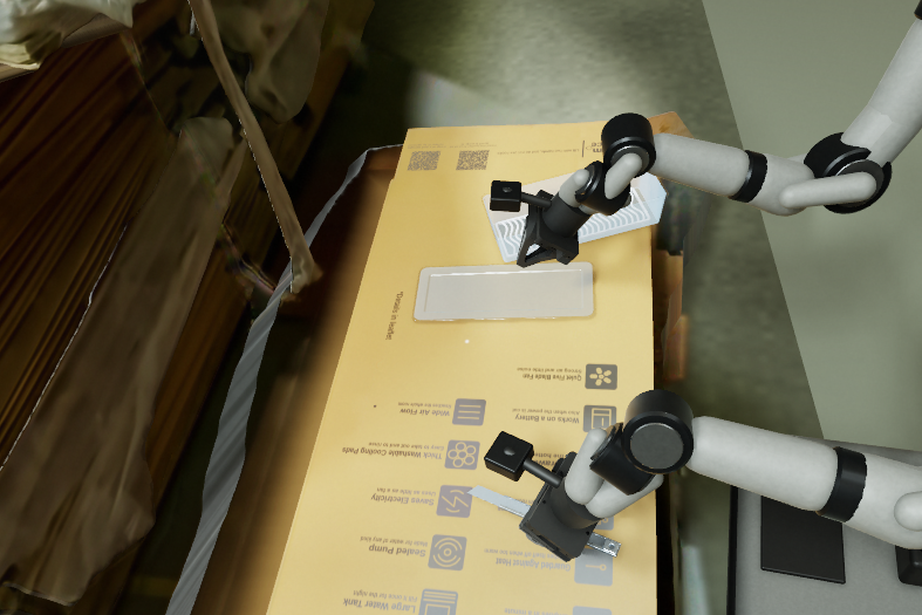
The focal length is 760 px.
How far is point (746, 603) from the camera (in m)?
1.454
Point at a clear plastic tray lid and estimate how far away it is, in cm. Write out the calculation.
Pixel: (435, 295)
Edges: (414, 294), (595, 290)
Apparent size = sqrt((595 - 414)**2 + (294 - 290)**2) = 181 px
True size ~ 28.9 cm
Distance from the camera = focal length * true size / apparent size = 760 * 28.9 / 181 = 121.3 cm
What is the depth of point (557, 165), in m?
1.391
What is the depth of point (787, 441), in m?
0.674
